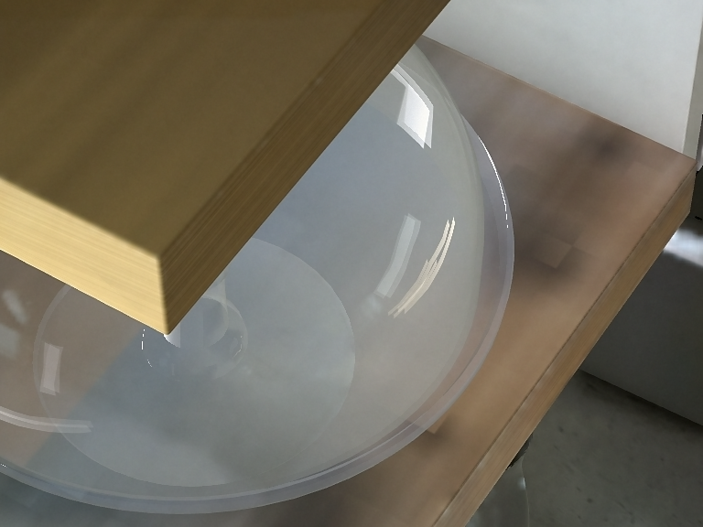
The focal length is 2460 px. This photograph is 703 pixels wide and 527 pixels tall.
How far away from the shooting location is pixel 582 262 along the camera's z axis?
3.803 feet

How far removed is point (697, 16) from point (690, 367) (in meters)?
0.592

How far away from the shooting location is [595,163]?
47.19 inches

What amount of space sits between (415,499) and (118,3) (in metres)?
0.369

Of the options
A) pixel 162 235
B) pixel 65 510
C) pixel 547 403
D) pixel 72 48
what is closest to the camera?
pixel 162 235

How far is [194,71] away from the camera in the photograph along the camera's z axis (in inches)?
29.59

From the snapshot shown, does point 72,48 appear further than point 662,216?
No

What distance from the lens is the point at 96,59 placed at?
0.754 metres

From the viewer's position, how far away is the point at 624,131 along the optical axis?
1.212 meters

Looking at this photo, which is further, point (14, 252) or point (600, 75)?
point (600, 75)

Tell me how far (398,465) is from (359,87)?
0.334 metres

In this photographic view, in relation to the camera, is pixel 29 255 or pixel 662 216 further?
pixel 662 216

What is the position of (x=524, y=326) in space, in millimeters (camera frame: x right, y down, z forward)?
(80, 29, 1134)

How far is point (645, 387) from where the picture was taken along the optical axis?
5.706 ft

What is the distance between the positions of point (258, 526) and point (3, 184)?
371 millimetres

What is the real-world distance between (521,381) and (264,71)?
0.393 meters

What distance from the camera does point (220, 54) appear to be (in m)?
0.756

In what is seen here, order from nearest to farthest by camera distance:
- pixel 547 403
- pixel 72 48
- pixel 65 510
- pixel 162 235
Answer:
pixel 162 235 < pixel 72 48 < pixel 65 510 < pixel 547 403

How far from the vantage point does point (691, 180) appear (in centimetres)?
120.6

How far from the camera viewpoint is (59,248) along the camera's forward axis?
2.401 ft

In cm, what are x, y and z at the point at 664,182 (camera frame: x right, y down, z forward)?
(15.1, -3.9, 119.1)

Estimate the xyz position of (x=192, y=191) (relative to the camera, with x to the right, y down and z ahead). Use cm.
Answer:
(-4.6, -2.1, 72.1)
